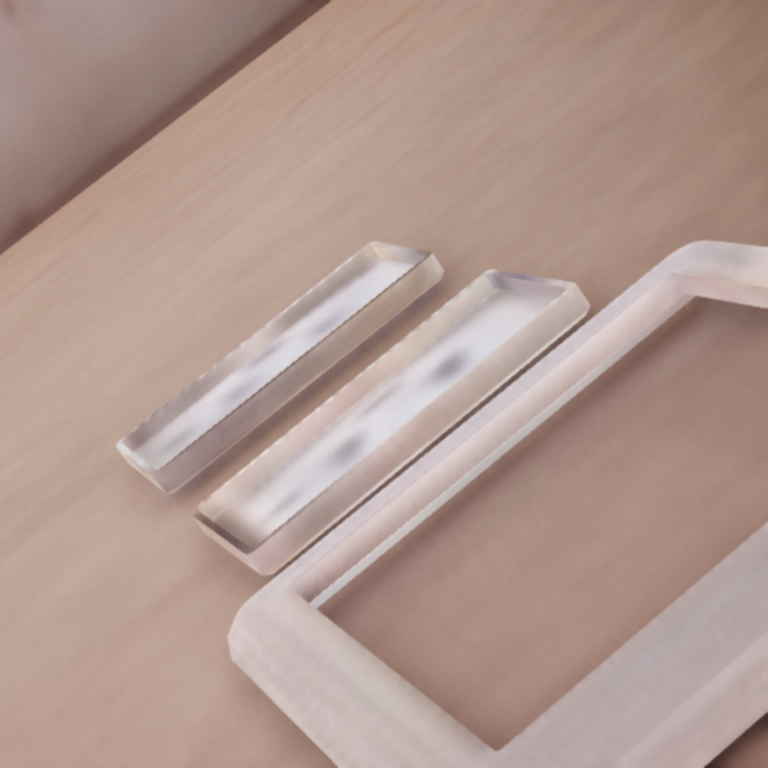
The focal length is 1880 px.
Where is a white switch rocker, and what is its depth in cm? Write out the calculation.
Position in the image: (282, 374)
Endpoints: (140, 472), (421, 249)
Span in pixels = sqrt((421 - 140)**2 + (472 - 249)**2) = 359 px
Real span ~ 6.5 cm
Distance from the camera = focal length * real span / span in pixels = 1880 * 6.5 / 359 = 34.0 cm
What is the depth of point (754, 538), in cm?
17.9
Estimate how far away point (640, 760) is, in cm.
16.8
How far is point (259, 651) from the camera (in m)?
0.230
